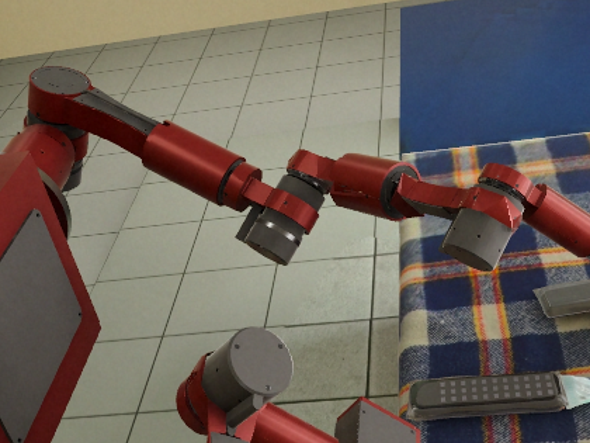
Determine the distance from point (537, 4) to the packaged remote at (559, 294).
43.2 inches
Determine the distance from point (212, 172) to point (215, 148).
1.5 inches
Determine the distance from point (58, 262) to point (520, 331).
22.9 inches
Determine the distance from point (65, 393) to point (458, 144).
32.4 inches
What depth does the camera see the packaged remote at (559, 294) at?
44.4 inches
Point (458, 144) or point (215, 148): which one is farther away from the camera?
Point (458, 144)
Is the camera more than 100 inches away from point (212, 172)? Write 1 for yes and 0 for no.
0
